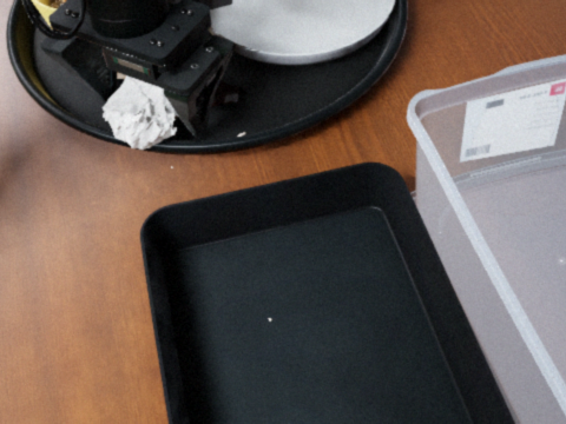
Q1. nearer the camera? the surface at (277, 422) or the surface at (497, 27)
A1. the surface at (277, 422)

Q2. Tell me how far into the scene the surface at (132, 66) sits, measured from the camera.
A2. approximately 52.9 cm

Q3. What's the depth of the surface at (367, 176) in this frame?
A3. approximately 54.4 cm

